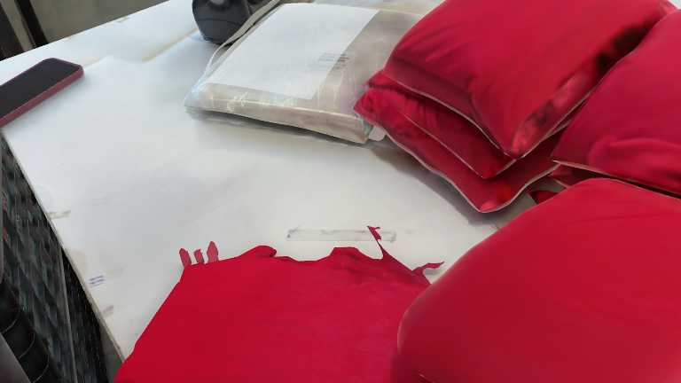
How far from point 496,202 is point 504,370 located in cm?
24.3

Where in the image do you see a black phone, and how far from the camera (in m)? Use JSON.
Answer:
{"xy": [28, 86], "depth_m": 0.940}

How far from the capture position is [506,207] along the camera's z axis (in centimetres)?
66.6

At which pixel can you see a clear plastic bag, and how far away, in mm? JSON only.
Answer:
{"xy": [281, 65], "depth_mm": 826}

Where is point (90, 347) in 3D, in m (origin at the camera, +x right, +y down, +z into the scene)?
(-0.506, 0.314, 1.534)

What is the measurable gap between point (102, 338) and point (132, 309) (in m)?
1.166

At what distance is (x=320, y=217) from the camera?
2.255 ft

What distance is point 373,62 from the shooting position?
0.811 m

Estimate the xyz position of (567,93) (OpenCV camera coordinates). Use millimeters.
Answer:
(176, -76, 590)

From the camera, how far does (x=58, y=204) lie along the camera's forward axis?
2.479 ft

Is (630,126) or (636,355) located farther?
(630,126)

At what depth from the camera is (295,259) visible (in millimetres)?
648

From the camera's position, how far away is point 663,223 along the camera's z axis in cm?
45.3

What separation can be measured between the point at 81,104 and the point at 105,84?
4.6cm

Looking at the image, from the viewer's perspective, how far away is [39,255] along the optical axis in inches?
52.34

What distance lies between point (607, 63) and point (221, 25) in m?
0.523

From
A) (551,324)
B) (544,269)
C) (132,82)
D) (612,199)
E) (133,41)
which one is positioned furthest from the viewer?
(133,41)

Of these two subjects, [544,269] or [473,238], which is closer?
[544,269]

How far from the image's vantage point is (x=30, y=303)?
115.6 centimetres
